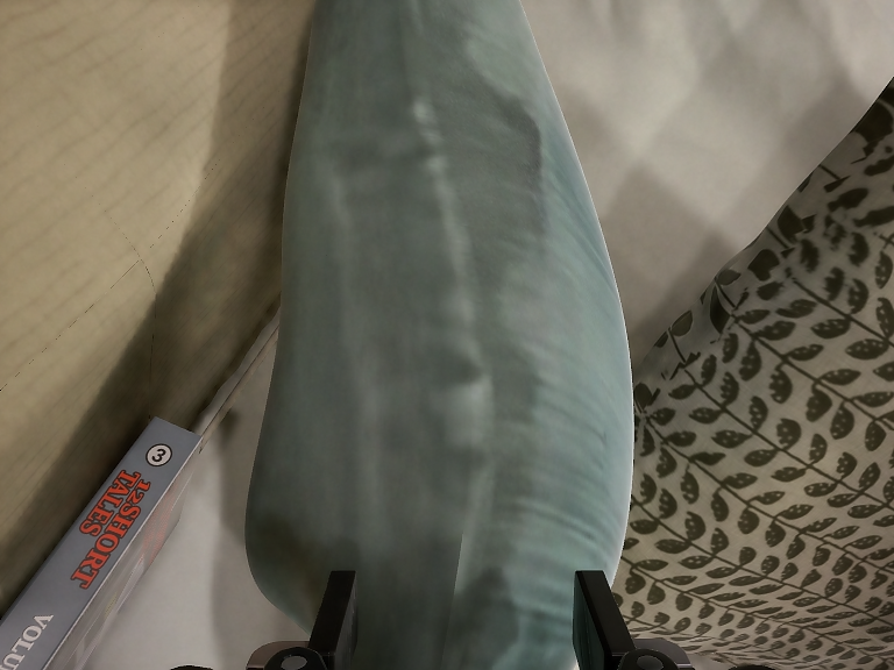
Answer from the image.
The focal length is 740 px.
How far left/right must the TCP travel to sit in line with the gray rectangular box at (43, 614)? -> left: 16 centimetres
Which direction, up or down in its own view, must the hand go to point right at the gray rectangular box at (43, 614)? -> down
